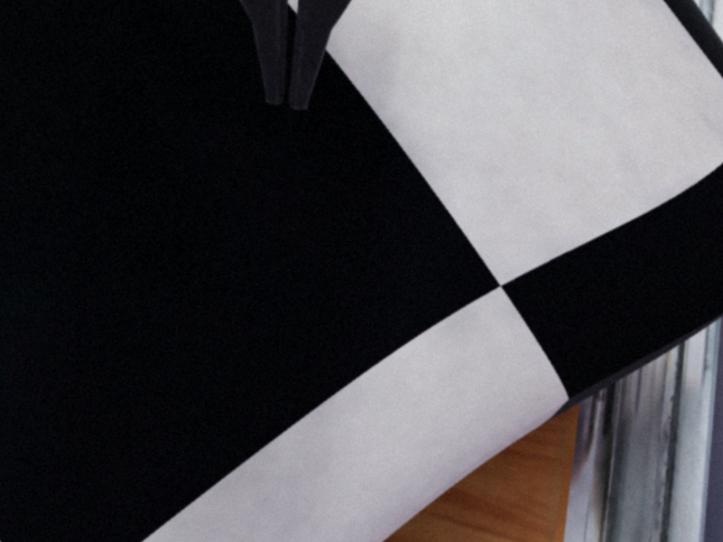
How much distance separates the camera from point (460, 399), in inches?
14.1 inches
the depth at point (139, 474), in inches?
12.6 inches
Next, the distance between point (402, 388) and point (460, 399). Measure in inches.
0.7 inches
Next: depth of point (609, 491) minus depth of point (429, 170). Measure in inches.
7.8 inches
how far apart point (609, 491) and point (429, 170)
Measure in inches.
9.8 inches
How far does point (158, 386) lie from the point of view of this shot, in inches?
12.8 inches
Give an estimate of the distance between point (683, 357) and point (158, 386). Measure in inches.
12.9 inches
Depth check: which is nearer the camera, point (683, 357) or point (402, 388)?
point (402, 388)
